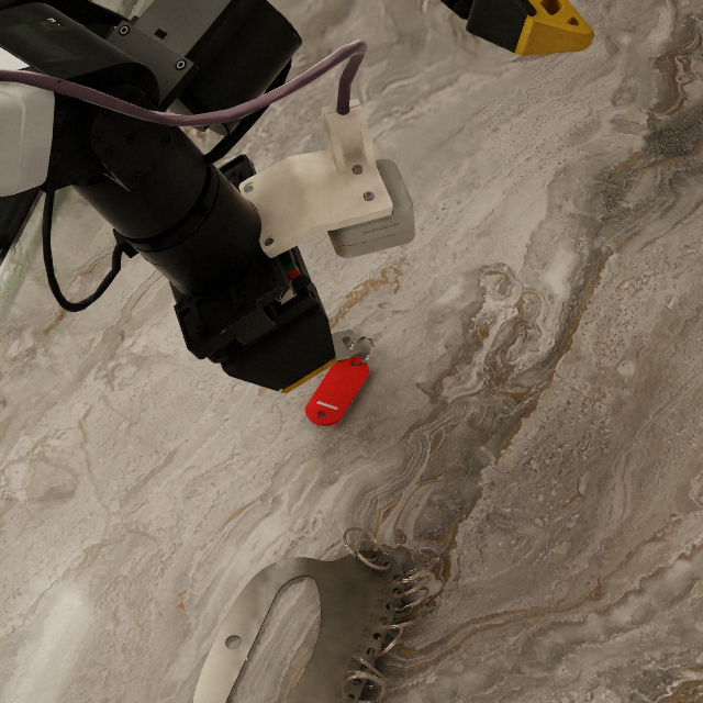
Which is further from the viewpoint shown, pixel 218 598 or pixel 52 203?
pixel 218 598

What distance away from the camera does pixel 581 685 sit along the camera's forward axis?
1197 millimetres

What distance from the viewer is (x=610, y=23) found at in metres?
1.501

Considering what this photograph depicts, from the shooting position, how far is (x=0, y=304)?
4.605ft

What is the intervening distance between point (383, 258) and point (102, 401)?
0.185 m

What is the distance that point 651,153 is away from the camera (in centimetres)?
142.5

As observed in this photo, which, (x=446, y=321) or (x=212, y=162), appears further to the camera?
(x=446, y=321)

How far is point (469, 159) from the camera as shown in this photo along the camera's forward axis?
56.62 inches

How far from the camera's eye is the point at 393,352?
1.349 meters

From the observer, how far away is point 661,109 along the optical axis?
1.448m

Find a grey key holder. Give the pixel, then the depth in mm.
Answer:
[359, 586], 1245 mm

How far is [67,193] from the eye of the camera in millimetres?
1456

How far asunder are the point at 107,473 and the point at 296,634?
0.154 m

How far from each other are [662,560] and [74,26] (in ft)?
1.364

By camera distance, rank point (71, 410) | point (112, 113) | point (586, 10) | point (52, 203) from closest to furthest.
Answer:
point (112, 113) → point (52, 203) → point (71, 410) → point (586, 10)

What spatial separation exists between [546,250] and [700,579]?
0.243 metres

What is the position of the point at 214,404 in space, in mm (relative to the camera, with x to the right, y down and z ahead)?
(-76, 30, 1338)

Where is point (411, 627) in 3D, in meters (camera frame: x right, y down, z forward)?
(0.031, 0.142, 1.230)
